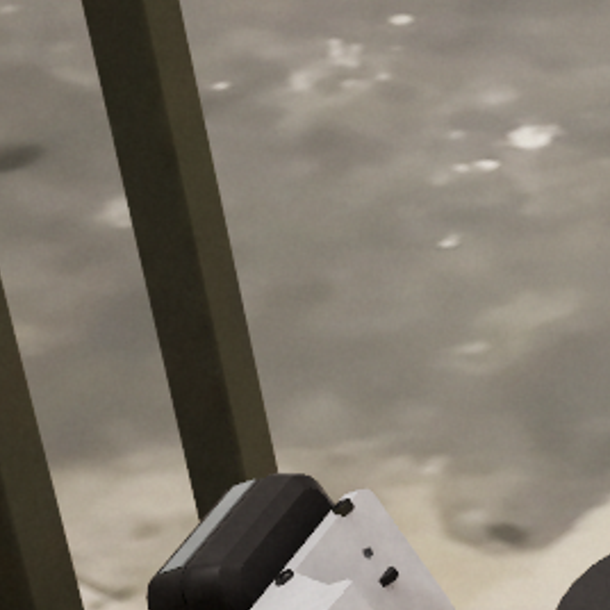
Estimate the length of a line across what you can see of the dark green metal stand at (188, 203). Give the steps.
Real size ≈ 2.4 cm
Edge pixels: (130, 216), (220, 196)
Size in pixels = √((220 − 130)² + (216 − 196)²) = 92 px
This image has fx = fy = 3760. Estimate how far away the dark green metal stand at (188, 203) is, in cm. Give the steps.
Depth = focal length × real size / size in pixels = 3760 × 2.4 / 92 = 98.1 cm
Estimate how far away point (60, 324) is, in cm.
132.8
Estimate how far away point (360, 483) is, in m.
1.225
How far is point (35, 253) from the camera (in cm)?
137.1
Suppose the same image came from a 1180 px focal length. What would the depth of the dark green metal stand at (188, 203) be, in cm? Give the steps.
Depth = focal length × real size / size in pixels = 1180 × 2.4 / 92 = 30.8 cm
